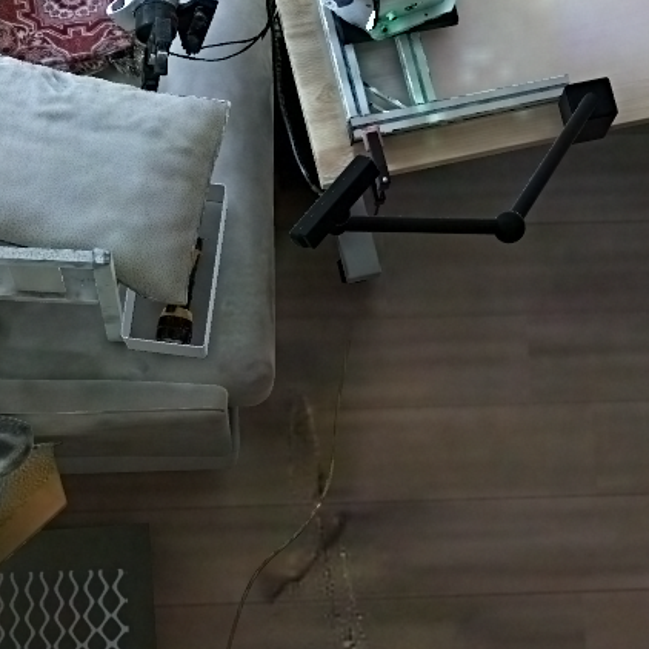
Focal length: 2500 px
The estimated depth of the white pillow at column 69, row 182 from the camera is 4.24 m.
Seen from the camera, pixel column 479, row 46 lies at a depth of 4.39 m.
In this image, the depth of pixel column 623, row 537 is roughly 4.95 m.
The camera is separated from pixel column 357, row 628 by 4.87 m.
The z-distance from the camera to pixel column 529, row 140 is 4.35 m.
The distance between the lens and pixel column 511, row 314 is 5.05 m.
